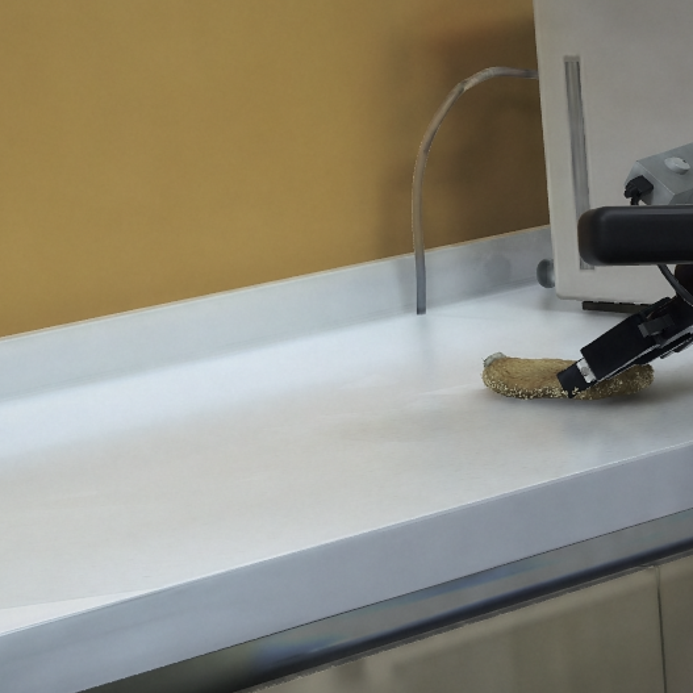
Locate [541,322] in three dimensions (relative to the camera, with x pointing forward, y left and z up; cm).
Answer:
(255.8, -16.5, 2.0)

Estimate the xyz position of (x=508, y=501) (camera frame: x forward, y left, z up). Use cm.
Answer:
(192.3, -10.3, -9.9)

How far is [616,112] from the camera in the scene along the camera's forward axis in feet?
8.25

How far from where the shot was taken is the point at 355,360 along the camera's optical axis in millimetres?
2450

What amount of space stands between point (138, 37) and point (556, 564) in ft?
2.27

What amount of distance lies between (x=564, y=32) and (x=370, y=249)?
0.882ft

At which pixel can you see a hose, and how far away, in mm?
[421,275], 2642 mm

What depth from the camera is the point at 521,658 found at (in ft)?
6.43

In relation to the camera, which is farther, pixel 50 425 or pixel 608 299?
pixel 608 299

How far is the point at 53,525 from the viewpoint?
1.94 metres

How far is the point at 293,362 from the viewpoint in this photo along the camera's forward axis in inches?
97.19

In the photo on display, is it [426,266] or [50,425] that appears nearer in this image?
[50,425]

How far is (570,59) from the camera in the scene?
8.341 ft

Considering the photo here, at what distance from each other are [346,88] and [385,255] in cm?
15.5

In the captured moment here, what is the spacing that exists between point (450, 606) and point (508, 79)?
907 mm

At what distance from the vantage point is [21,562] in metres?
1.84

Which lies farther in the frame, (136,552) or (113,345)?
(113,345)

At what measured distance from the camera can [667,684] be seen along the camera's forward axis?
6.731 ft
